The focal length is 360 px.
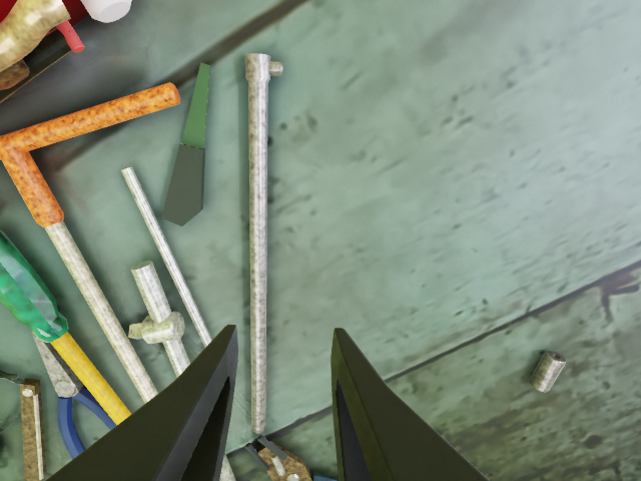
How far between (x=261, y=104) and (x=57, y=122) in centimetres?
11.0

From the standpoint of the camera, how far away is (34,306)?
0.208m

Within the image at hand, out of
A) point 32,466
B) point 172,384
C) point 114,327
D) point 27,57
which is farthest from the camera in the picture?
point 32,466

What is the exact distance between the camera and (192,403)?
6.7cm

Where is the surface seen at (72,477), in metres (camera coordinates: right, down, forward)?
(-0.035, 0.034, 0.048)

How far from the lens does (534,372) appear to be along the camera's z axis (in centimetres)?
27.1

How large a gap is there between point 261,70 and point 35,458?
32.8 centimetres

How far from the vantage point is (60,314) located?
0.226 meters

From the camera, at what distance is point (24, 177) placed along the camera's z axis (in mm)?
188

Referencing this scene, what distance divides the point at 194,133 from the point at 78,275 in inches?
4.49

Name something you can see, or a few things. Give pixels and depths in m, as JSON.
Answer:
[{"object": "long grey metal rod", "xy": [260, 76], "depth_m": 0.183}, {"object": "green blade scraper", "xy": [185, 188], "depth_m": 0.203}]

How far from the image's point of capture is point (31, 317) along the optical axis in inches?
8.21

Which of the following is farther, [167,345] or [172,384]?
[167,345]

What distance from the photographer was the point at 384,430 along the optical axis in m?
0.063

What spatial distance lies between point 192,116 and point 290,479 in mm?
275

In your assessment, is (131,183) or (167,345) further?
(167,345)

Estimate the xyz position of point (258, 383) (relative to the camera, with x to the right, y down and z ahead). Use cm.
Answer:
(-4.4, 10.0, 24.7)

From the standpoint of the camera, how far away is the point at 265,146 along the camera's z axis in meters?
0.198
